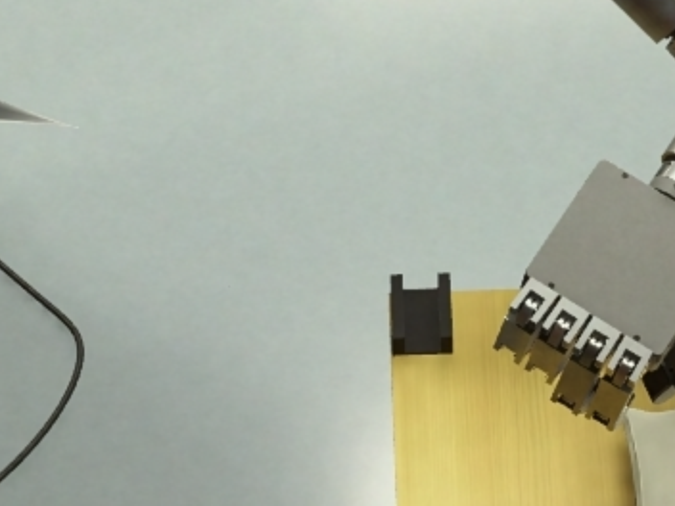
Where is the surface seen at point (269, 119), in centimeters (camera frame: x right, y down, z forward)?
(-7.6, -14.8, 533.9)

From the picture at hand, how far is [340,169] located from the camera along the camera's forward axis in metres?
5.280

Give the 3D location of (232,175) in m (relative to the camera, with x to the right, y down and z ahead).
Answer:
(-0.115, -0.085, 5.278)

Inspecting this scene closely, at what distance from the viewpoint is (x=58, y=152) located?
5.310m

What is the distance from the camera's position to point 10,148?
17.441 feet

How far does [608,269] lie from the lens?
3686 millimetres

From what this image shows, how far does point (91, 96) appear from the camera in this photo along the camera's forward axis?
5372 millimetres

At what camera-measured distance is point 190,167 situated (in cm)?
528.8

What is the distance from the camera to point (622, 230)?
370.0 centimetres

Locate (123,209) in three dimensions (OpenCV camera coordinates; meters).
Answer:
(-0.232, -0.047, 5.244)

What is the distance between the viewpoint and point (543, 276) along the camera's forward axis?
12.068ft

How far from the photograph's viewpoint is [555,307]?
3.666 meters
